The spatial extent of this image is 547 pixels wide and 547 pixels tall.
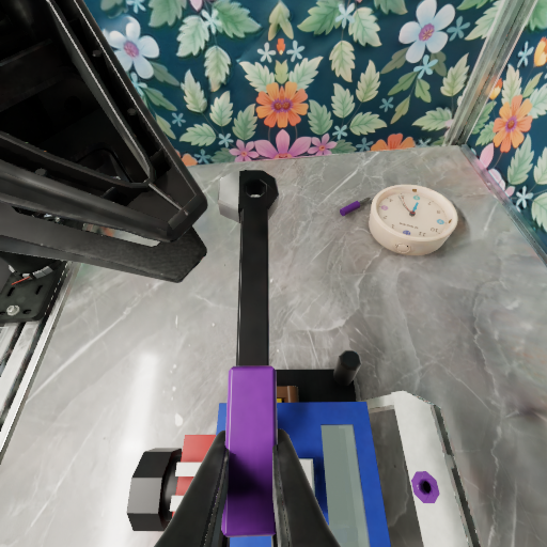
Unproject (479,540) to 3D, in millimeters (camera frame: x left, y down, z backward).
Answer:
(-123, 159, -180)

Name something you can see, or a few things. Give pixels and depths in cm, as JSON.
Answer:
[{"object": "lever", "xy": [247, 405], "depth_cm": 8.3}, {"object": "round clock", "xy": [400, 227], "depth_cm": 45.6}]

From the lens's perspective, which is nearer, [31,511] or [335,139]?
[31,511]

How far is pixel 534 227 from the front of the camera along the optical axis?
499 millimetres

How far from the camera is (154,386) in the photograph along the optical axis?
1.197 ft

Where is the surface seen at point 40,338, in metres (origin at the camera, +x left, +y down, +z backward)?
(0.316, 0.087, -0.408)

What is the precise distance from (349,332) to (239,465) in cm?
33.3

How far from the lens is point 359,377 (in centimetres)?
35.8

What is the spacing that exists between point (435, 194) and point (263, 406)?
1.652 ft

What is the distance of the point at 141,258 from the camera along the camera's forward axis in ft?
0.310

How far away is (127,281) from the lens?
0.459 metres

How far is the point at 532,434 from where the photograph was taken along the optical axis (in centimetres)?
31.6

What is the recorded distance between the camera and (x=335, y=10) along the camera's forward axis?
1.626ft

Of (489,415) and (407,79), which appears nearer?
(489,415)

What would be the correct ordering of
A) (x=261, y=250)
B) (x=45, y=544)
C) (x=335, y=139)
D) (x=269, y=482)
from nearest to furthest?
(x=269, y=482)
(x=261, y=250)
(x=45, y=544)
(x=335, y=139)

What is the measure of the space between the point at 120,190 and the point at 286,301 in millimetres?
361

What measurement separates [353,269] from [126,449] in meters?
0.362

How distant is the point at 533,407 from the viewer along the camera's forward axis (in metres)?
0.330
